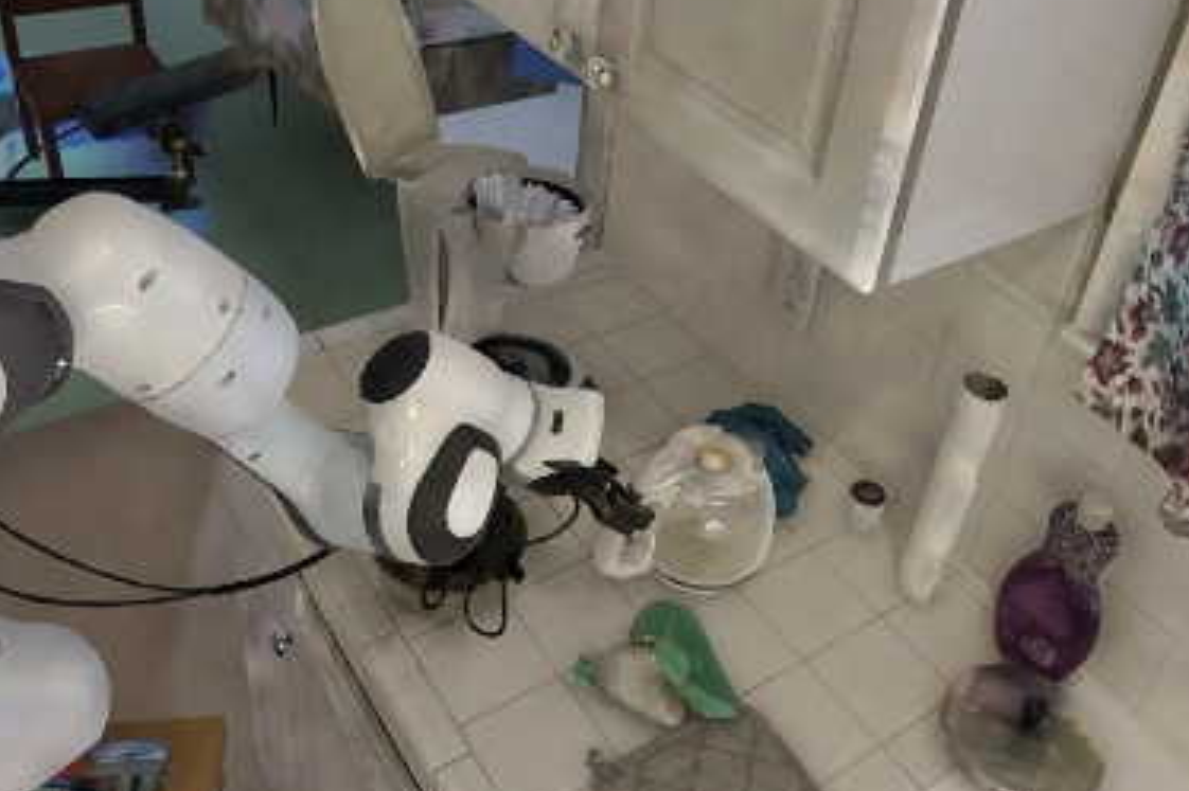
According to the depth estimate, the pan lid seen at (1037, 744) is 107.4 cm from the camera.
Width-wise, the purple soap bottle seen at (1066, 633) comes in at 9.1 cm.
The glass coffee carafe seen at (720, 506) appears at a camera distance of 116.0 cm.
